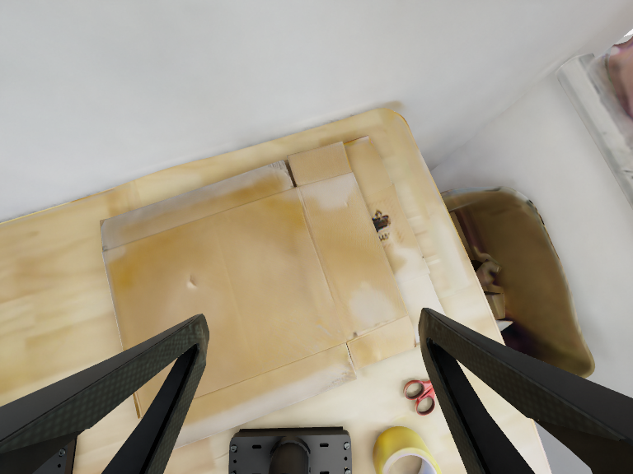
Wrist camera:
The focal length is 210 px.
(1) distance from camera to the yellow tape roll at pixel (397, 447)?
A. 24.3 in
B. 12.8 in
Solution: B. 12.8 in
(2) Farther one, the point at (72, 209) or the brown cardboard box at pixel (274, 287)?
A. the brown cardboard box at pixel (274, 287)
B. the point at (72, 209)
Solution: B. the point at (72, 209)
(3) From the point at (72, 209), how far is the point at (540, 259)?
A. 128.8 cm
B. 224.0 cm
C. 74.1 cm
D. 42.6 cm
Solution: A. 128.8 cm
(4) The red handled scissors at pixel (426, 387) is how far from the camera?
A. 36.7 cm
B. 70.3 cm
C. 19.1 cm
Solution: A. 36.7 cm
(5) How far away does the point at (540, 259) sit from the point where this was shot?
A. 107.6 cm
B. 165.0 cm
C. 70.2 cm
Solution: C. 70.2 cm
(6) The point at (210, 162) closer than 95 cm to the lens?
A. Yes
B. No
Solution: A. Yes
